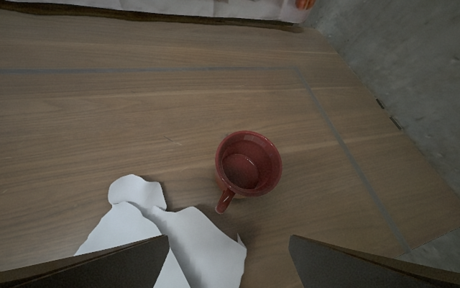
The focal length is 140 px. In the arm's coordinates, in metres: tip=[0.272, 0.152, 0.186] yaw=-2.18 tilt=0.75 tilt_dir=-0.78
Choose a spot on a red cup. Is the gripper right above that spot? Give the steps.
Red cup: pixel (248, 169)
Spot straight below the gripper: (214, 223)
Gap right in the picture ≈ 0.057 m
Gap up in the picture ≈ 0.087 m
Picture right, in the arm's axes = (cos(yaw), sin(yaw)) = (cos(-2.18), sin(-2.18)) = (-0.572, -0.820)
Picture up, in the arm's axes = (-sin(yaw), cos(yaw)) = (0.820, -0.572)
Move = gap right × picture right + gap up × picture up = 0.057 × (-0.572, -0.820) + 0.087 × (0.820, -0.572) = (0.039, -0.097) m
New position = tip + move = (0.272, 0.152) + (0.039, -0.097) = (0.311, 0.055) m
Distance to move = √(0.039² + (-0.097)²) = 0.105 m
Lined up (within 0.02 m)? 0.105 ≥ 0.02, so no
